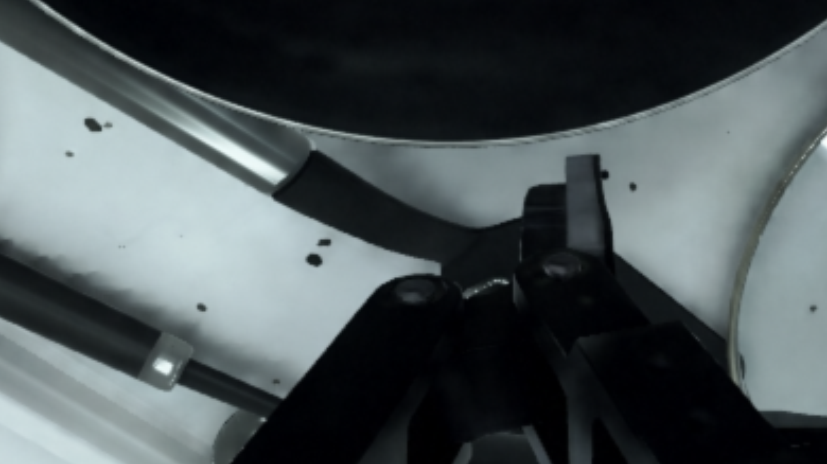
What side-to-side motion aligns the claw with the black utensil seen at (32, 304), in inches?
8 in left
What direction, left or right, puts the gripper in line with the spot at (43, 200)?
left
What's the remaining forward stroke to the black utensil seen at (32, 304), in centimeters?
11 cm
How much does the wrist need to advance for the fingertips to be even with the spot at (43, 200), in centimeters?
13 cm
